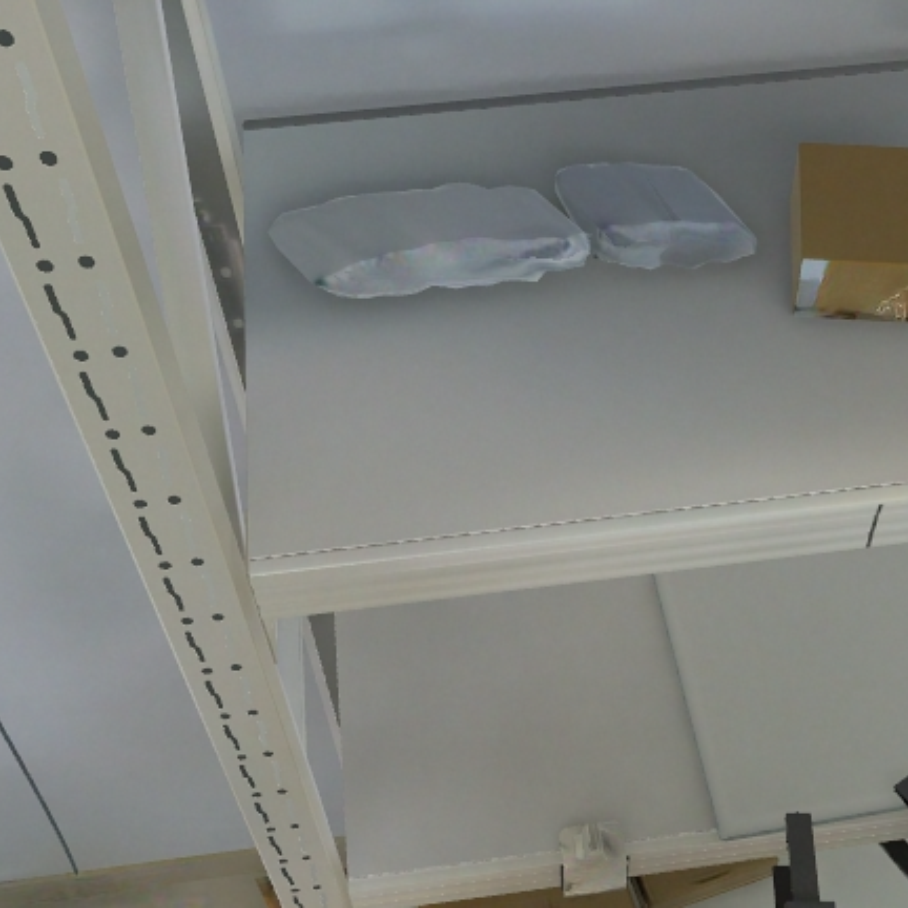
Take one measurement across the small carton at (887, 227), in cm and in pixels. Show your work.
True size ≈ 12.0 cm
Edge pixels: (883, 321), (892, 147)
Size in pixels = √((892 − 883)² + (321 − 147)²) = 174 px
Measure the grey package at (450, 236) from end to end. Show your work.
True size ≈ 19.1 cm
Edge pixels: (284, 254), (573, 223)
Size in pixels = √((573 − 284)² + (254 − 223)²) = 291 px
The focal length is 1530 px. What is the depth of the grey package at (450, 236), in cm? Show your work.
Depth = focal length × true size / size in pixels = 1530 × 19.1 / 291 = 100.4 cm
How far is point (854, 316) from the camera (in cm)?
98.9
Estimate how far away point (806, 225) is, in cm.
96.9
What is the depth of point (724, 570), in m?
1.44
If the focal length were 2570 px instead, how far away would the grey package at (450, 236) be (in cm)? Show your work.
Depth = focal length × true size / size in pixels = 2570 × 19.1 / 291 = 168.7 cm
